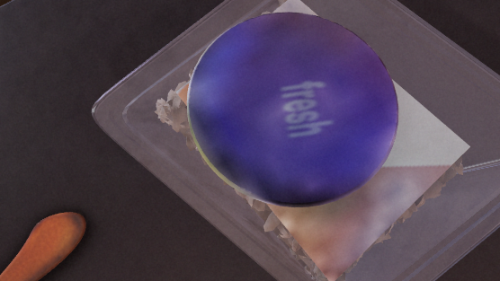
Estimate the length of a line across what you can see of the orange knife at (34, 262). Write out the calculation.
Real span: about 2.1 cm
Edge pixels: (20, 250), (47, 273)
Span in the image = sqrt((47 - 20)^2 + (273 - 250)^2) = 35 px
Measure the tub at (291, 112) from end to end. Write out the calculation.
Real span: about 9.6 cm
Edge pixels: (187, 109), (398, 109)
Span in the image = 398 - 187 = 211 px
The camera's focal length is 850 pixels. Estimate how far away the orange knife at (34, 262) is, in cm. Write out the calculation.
Depth = focal length * real span / span in the image = 850 * 2.1 / 35 = 51.0 cm
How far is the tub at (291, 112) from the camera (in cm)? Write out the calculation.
Depth = focal length * real span / span in the image = 850 * 9.6 / 211 = 38.7 cm
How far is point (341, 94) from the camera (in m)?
0.391
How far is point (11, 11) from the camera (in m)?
0.547
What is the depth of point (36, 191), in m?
0.516
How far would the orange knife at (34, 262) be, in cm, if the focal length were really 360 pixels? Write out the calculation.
Depth = focal length * real span / span in the image = 360 * 2.1 / 35 = 21.6 cm
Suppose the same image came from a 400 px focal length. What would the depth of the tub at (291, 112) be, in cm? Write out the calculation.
Depth = focal length * real span / span in the image = 400 * 9.6 / 211 = 18.2 cm
